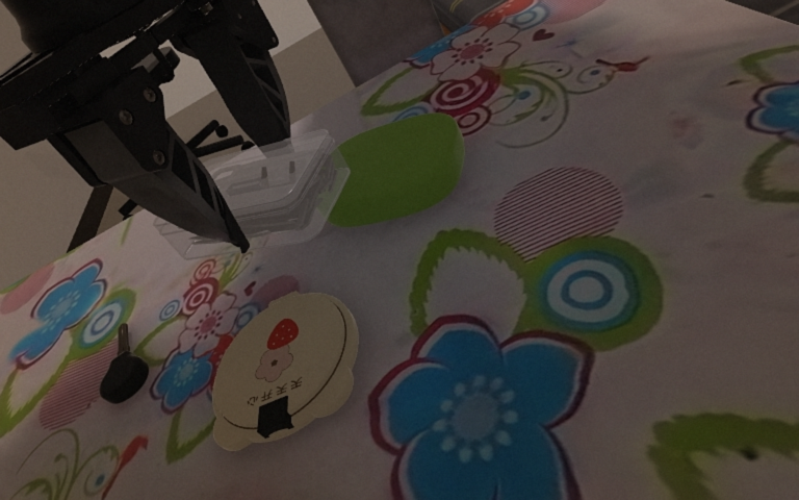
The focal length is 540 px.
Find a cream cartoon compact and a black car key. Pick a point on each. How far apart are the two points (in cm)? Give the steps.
Cream cartoon compact: at (277, 361), depth: about 25.5 cm
Black car key: at (118, 381), depth: about 30.1 cm
Offset across the image: about 10.1 cm
Depth offset = 30.1 - 25.5 = 4.6 cm
Distance = sqrt(offset across the image^2 + depth offset^2) = sqrt(10.1^2 + 4.6^2) = 11.1 cm
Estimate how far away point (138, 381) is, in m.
0.302
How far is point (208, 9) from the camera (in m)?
0.220
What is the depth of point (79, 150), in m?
0.201
